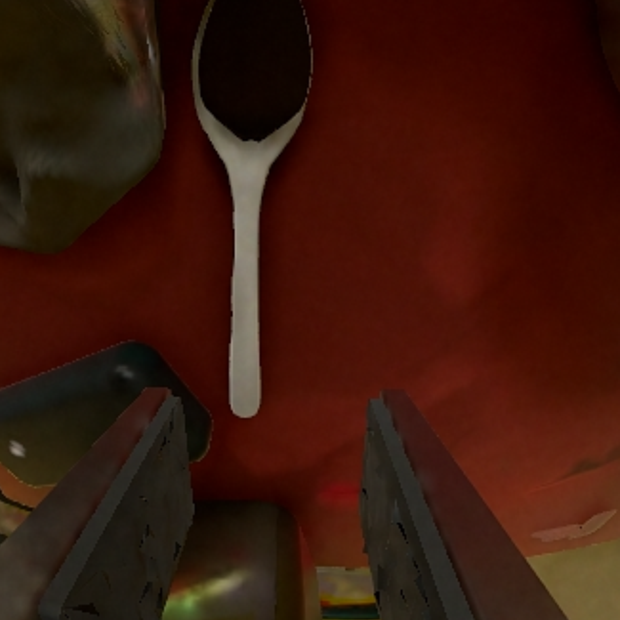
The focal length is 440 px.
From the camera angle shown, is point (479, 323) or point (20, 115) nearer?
point (20, 115)

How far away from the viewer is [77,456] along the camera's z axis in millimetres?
164

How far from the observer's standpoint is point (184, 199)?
125mm

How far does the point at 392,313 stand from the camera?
0.149 metres

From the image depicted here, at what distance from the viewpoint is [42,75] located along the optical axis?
0.069m

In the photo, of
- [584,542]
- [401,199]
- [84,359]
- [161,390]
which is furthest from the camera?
[584,542]

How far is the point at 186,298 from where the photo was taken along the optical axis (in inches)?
5.71

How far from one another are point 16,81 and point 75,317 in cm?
9.9

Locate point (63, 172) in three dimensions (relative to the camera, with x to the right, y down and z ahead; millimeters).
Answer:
(-56, -30, 87)

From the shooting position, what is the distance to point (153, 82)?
0.082 m

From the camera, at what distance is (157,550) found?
5.0 centimetres

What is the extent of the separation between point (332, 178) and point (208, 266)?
4.8 centimetres

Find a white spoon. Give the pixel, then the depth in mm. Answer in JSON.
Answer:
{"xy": [248, 79], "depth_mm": 96}

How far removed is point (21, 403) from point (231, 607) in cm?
11.7

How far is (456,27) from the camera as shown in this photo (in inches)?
3.81

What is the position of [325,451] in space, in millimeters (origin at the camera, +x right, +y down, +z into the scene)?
(7, 63, 192)

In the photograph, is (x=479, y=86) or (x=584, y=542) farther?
(x=584, y=542)

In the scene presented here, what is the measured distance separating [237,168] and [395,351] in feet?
0.284
